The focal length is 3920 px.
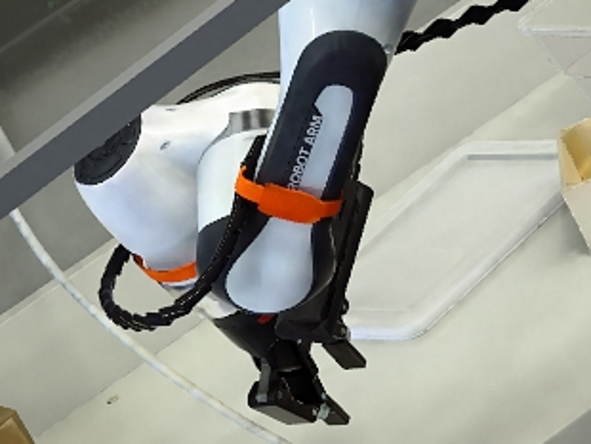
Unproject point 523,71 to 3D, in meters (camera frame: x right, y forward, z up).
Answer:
(0.211, 3.632, 0.140)

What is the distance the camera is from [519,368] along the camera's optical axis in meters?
3.143

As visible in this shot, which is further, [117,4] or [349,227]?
[117,4]

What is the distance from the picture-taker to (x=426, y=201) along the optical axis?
350.5cm

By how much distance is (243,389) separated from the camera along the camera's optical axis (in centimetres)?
335.4

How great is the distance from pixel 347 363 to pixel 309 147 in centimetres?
41.6

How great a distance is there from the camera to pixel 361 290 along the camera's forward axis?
3.400 metres

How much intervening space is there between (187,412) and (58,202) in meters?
0.236

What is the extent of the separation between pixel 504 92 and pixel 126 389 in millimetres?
463

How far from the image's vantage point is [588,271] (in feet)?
10.638

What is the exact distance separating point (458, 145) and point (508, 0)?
0.851 m

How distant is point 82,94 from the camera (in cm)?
345.8

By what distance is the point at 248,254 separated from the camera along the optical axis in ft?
9.063

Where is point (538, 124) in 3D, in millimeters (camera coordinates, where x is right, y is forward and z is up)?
(221, 3562, 88)

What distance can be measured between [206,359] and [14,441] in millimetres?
236

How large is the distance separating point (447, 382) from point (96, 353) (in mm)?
424

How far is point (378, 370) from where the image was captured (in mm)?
3262

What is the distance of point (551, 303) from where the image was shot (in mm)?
3220

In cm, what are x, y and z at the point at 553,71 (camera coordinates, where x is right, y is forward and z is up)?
(24.0, 364.6, 14.0)
